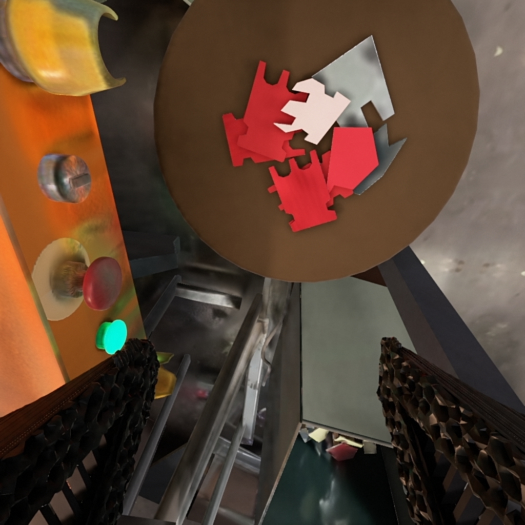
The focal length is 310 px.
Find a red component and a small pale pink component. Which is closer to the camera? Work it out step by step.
Red component: at (297, 201), depth ~ 32.6 cm
Small pale pink component: at (319, 116), depth ~ 28.4 cm
Compare the depths: 28.4 < 32.6
Closer to the camera: small pale pink component
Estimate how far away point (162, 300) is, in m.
0.876
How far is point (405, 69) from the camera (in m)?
0.268
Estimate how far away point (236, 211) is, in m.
0.347
